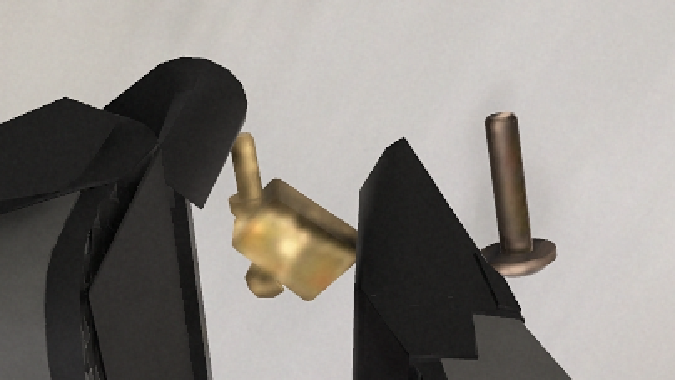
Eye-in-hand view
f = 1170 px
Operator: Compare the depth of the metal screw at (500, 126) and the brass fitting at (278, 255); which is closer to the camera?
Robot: The brass fitting
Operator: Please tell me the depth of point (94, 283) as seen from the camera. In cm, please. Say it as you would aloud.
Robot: Nine centimetres
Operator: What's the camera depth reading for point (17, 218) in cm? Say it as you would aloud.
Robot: Nine centimetres
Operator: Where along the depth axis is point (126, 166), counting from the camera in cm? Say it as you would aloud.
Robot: Nine centimetres
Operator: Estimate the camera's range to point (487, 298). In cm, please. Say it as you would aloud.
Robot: Eleven centimetres
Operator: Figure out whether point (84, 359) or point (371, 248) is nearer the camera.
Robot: Point (84, 359)
